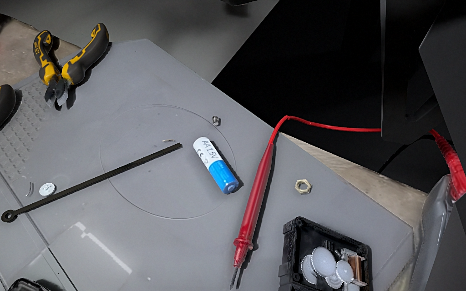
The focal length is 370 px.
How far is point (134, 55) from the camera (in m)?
0.383
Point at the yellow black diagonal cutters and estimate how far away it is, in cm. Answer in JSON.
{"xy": [101, 43], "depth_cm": 37.4}
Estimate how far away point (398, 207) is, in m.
0.261
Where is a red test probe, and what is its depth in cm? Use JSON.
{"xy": [245, 228], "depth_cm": 24.2}
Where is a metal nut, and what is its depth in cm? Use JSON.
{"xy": [303, 181], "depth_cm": 27.3}
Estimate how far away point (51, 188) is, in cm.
28.2
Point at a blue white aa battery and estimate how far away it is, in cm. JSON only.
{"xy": [217, 172], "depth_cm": 26.9}
